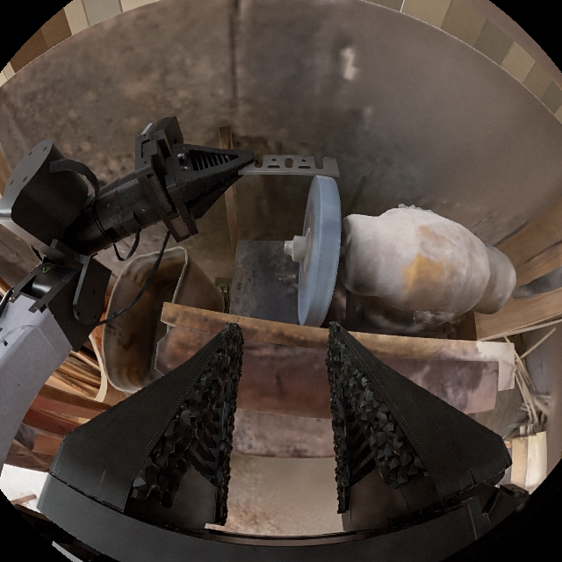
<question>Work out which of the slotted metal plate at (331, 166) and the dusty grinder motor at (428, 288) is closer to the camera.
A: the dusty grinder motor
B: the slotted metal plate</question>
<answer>A</answer>
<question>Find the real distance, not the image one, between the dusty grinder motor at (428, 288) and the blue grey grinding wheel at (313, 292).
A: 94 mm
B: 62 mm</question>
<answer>A</answer>
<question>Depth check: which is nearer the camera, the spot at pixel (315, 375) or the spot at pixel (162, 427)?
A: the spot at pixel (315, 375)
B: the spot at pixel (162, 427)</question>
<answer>B</answer>
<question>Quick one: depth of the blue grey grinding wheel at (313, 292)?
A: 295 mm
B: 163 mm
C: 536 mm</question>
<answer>B</answer>
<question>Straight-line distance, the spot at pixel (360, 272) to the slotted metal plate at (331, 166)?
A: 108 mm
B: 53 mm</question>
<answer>A</answer>
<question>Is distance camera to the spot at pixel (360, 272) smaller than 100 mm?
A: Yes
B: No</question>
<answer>B</answer>
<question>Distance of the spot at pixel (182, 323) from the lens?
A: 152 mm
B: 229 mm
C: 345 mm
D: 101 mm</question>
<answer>A</answer>
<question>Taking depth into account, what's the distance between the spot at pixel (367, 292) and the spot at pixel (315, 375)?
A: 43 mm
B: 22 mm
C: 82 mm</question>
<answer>C</answer>
